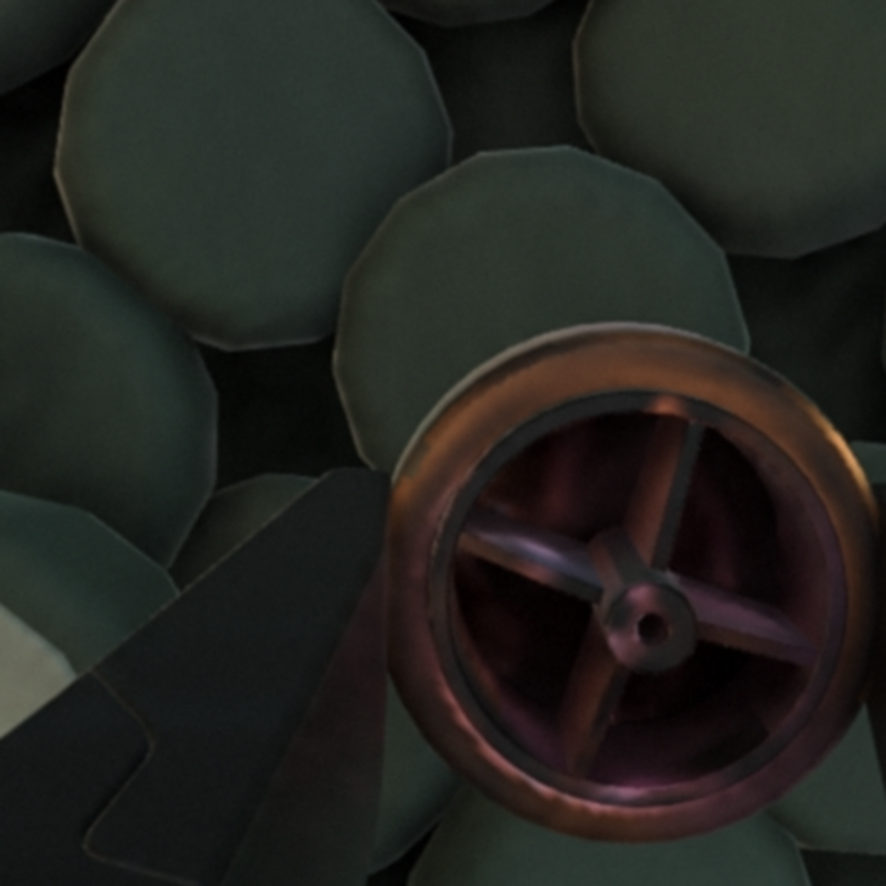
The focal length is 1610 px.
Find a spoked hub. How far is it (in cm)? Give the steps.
Position in the image: (703, 585)
Opposite edges: (427, 597), (847, 597)
Size in the image = 847 - 427 = 420 px
Actual size: about 2.6 cm
Depth = focal length * actual size / size in the image = 1610 * 2.6 / 420 = 10.0 cm
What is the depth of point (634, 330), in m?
0.102
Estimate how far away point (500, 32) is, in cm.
19.5
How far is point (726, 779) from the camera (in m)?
0.099
